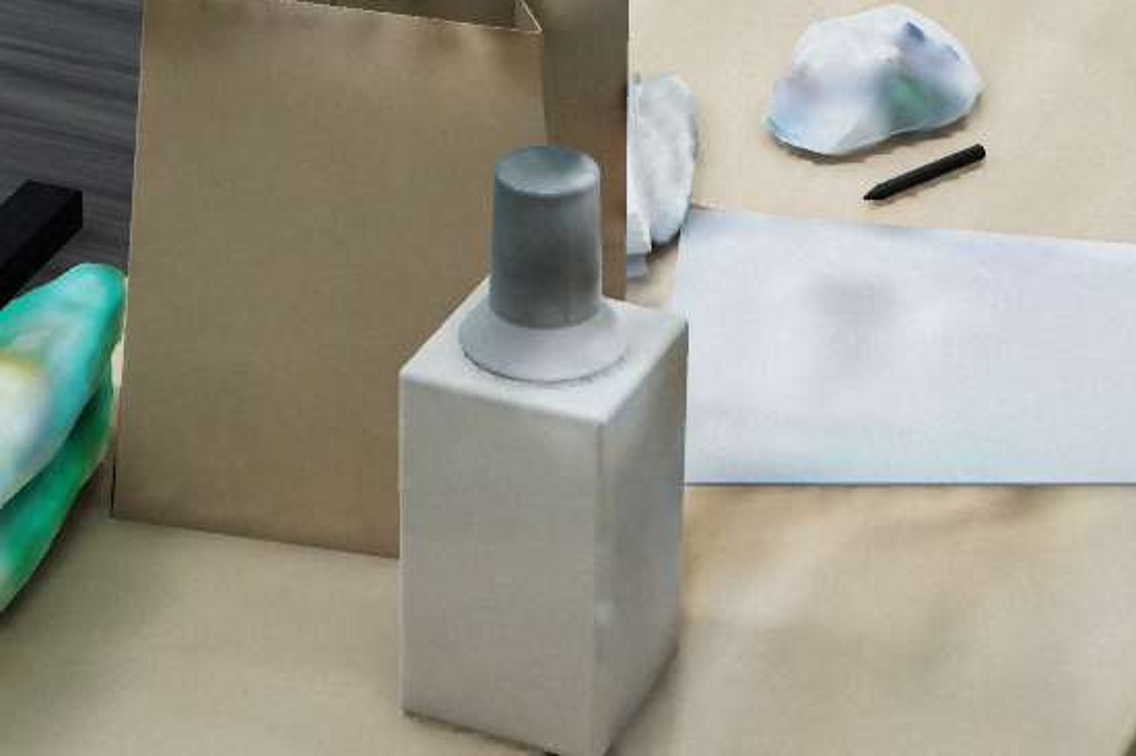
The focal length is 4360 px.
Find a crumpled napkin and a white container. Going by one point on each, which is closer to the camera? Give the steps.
Crumpled napkin: at (858, 73), depth ≈ 239.5 cm
White container: at (532, 373), depth ≈ 181.1 cm
Depths: 181.1 < 239.5
Closer: white container
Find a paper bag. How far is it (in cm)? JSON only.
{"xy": [248, 275], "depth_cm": 198.0}
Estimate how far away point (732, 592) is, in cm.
199.5
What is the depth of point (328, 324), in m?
1.979
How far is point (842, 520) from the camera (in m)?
2.051
